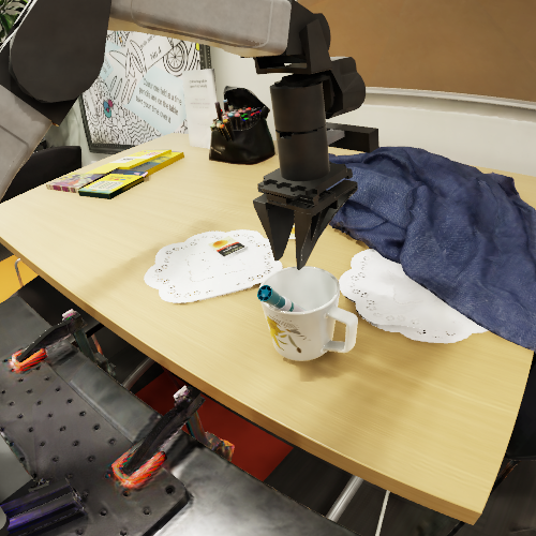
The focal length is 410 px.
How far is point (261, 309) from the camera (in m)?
0.596
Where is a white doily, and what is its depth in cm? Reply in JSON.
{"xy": [431, 317], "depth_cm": 52.3}
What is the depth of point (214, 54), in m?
1.484
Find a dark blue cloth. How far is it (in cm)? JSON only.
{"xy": [411, 189], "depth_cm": 69.8}
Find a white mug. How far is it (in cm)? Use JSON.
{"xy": [302, 286], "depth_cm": 52.7}
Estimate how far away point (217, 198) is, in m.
1.000
